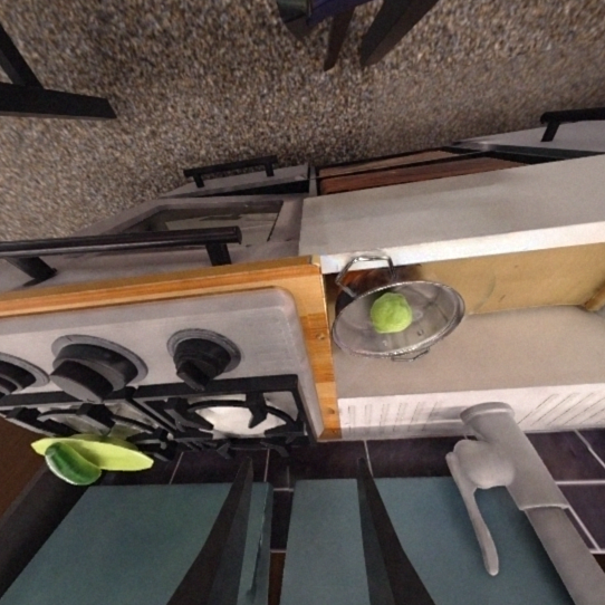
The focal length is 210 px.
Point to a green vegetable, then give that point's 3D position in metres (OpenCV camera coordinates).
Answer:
(384, 318), at (0.062, 0.010, 0.152)

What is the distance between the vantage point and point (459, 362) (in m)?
0.222

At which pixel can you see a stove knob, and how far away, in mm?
(192, 358), 131 mm

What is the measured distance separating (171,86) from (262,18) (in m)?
0.232

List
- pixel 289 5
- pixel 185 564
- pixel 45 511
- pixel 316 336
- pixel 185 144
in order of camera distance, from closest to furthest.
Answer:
pixel 289 5 < pixel 316 336 < pixel 185 564 < pixel 45 511 < pixel 185 144

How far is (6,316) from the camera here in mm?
148

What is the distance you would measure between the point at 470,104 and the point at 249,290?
67.5 cm

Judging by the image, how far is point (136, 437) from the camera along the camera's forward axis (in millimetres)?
218

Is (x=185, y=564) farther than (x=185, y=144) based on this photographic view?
No

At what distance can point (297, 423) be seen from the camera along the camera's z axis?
0.198 m

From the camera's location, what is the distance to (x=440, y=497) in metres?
0.211

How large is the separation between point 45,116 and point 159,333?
55.5 cm

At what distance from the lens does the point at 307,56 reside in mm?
394

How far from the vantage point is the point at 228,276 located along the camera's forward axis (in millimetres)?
121

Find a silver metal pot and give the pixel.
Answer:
[355,332]

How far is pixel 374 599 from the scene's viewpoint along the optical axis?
0.074 m

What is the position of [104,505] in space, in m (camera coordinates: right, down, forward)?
(-0.223, 0.228, 0.261)

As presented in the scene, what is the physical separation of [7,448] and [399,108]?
119.0 centimetres

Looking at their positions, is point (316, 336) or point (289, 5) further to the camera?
point (316, 336)

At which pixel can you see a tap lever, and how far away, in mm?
[468, 464], 191 mm

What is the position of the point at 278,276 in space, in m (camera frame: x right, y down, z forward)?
(-0.013, -0.017, 0.120)
